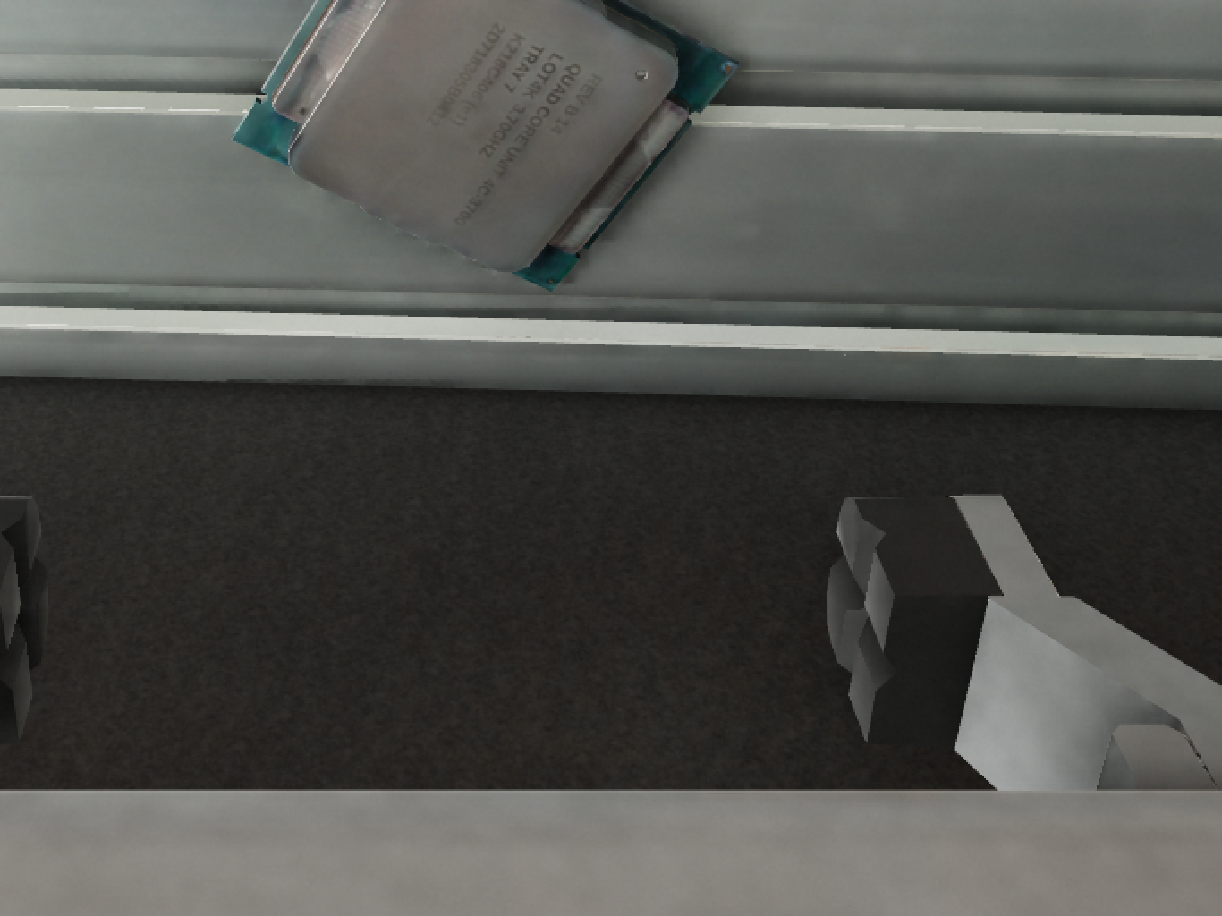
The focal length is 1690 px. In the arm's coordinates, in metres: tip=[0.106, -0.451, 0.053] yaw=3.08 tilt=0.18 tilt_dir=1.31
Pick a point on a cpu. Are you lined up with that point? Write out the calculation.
Cpu: at (448, 84)
Spot straight below the gripper: (442, 123)
Offset right in the image ≈ 0.001 m
Offset up in the image ≈ 0.006 m
Image right, in the arm's axes = (cos(yaw), sin(yaw)) = (cos(3.08), sin(3.08)) = (-0.998, 0.062)
Image up, in the arm's axes = (-sin(yaw), cos(yaw)) = (-0.062, -0.998)
Move = offset right · image right + offset up · image up = 0.001 · (-0.998, 0.062) + 0.006 · (-0.062, -0.998) = (-0.001, -0.006) m
New position = tip + move = (0.106, -0.451) + (-0.001, -0.006) = (0.105, -0.457) m
Distance to move = √((-0.001)² + (-0.006)²) = 0.006 m
Lined up (within 0.02 m)? 0.006 < 0.02, so yes
